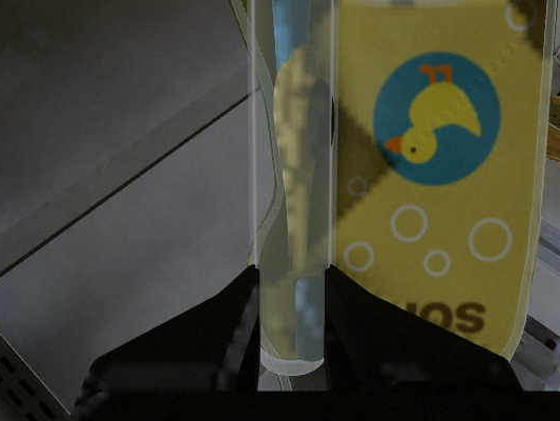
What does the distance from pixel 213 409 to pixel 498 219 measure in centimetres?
11.3

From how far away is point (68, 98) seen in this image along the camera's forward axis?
0.594 m

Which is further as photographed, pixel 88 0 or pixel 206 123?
pixel 88 0

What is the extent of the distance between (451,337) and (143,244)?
43.3cm

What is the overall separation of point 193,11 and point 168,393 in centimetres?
67.6

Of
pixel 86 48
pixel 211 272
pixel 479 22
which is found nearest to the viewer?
pixel 479 22

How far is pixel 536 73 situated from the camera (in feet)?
0.501

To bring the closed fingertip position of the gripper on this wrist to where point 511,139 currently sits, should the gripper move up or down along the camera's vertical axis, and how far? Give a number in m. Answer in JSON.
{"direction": "up", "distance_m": 0.040}

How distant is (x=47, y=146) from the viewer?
1.822 ft

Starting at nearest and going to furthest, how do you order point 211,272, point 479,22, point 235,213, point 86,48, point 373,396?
point 373,396 < point 479,22 < point 211,272 < point 235,213 < point 86,48

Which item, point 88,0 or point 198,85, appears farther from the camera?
point 88,0

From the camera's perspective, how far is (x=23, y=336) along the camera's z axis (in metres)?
0.445

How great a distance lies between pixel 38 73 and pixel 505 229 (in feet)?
1.897

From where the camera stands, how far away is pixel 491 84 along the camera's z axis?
153 millimetres

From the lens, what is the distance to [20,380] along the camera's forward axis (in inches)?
16.67

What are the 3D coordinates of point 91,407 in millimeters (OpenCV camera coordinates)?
(-25, 26, 74)

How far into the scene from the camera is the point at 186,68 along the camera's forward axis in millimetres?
631

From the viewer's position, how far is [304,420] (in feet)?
0.240

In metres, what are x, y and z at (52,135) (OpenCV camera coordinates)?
(-0.227, -0.075, 0.564)

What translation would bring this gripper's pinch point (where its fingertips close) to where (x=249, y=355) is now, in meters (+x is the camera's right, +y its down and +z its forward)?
(-0.011, 0.015, -0.018)

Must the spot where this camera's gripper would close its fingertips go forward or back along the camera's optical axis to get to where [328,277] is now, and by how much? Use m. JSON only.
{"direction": "back", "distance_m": 0.020}

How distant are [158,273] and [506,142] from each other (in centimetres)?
37.5

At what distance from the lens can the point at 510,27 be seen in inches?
5.94

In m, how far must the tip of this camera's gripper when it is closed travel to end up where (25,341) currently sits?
0.359

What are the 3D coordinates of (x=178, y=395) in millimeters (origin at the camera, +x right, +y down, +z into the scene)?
(-14, 25, 75)

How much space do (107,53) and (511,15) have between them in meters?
0.564

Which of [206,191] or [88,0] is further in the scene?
[88,0]
